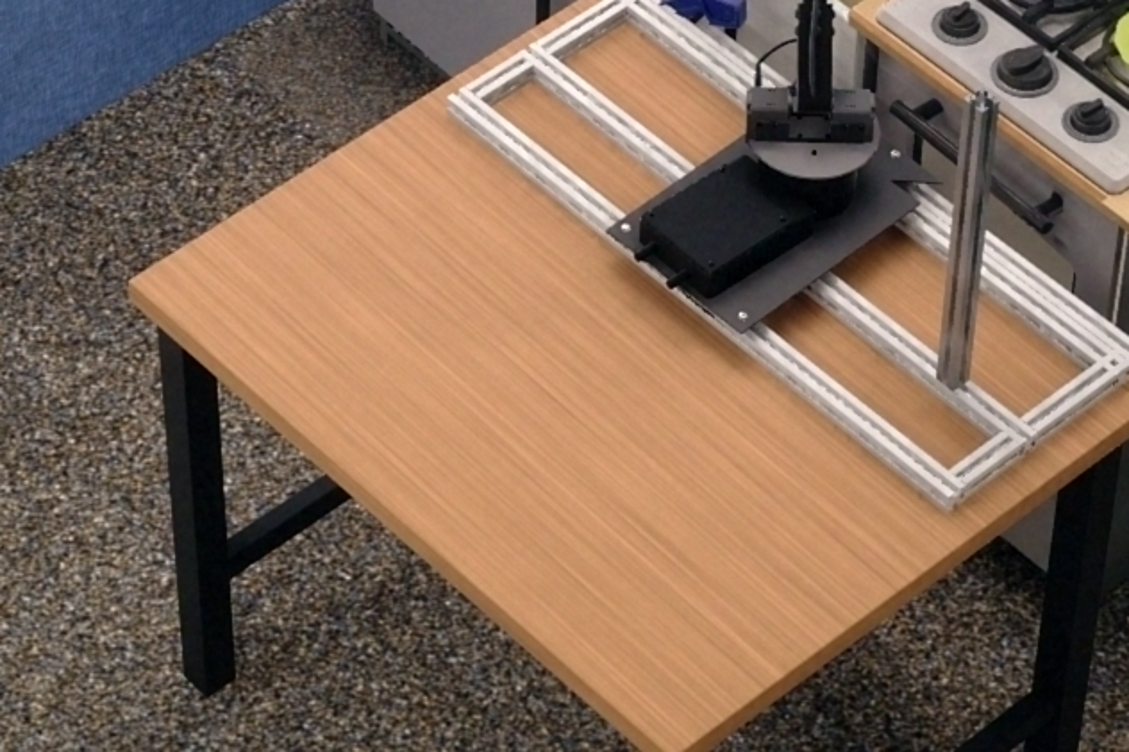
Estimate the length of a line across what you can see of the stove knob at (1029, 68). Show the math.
Actual size ~ 4.6 cm
Opposite edges: (998, 75), (1050, 64)
Size in the image = sqrt((1050 - 998)**2 + (75 - 64)**2) = 53 px
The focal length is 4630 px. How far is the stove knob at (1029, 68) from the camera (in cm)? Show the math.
Distance from the camera = focal length * actual size / size in the image = 4630 * 4.6 / 53 = 401.8 cm
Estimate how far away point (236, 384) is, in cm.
377.5
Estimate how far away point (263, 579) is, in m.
4.293
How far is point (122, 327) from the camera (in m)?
4.516
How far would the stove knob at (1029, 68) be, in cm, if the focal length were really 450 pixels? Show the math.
Distance from the camera = focal length * actual size / size in the image = 450 * 4.6 / 53 = 39.1 cm
